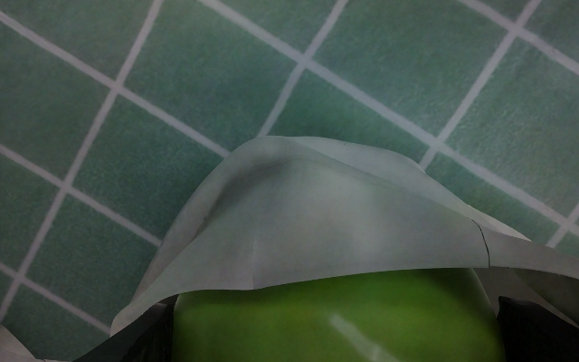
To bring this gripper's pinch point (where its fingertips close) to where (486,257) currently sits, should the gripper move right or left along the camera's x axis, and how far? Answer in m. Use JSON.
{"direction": "right", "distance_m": 0.022}

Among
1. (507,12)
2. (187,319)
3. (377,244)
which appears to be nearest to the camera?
(377,244)

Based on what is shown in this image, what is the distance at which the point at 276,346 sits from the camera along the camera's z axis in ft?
0.399

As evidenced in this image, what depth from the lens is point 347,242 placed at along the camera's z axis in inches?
4.33

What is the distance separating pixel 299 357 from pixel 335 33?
4.08 inches

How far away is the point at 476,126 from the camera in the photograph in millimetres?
190

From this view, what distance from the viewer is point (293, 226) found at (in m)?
0.116

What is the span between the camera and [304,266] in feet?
0.364

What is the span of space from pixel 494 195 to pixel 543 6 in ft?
0.186

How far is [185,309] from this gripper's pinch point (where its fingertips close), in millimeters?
42

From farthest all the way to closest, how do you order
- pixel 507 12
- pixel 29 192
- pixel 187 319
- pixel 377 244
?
1. pixel 29 192
2. pixel 507 12
3. pixel 187 319
4. pixel 377 244

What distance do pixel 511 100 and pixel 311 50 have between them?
61 millimetres

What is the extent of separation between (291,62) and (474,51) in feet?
0.176

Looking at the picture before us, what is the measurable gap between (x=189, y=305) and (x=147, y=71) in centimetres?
8.8

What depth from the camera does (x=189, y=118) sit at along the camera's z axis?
20.1 cm

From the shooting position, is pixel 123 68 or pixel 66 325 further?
pixel 66 325

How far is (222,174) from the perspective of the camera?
15.1 centimetres

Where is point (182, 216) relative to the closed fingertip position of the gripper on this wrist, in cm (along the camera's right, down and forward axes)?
(-3.8, -3.1, 0.2)

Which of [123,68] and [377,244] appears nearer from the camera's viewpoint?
[377,244]

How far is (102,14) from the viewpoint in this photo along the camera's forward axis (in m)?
0.196

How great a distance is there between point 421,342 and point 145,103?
0.396ft

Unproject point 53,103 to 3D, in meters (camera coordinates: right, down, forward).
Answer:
(-0.076, -0.025, 0.205)

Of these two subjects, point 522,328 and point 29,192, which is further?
point 29,192

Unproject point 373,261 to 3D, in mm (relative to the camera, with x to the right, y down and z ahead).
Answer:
(14, 13, 106)

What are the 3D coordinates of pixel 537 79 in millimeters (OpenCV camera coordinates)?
(72, -30, 186)

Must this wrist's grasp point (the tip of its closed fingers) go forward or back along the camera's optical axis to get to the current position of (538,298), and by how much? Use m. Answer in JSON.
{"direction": "forward", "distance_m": 0.036}

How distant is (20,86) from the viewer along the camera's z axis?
20.5 centimetres
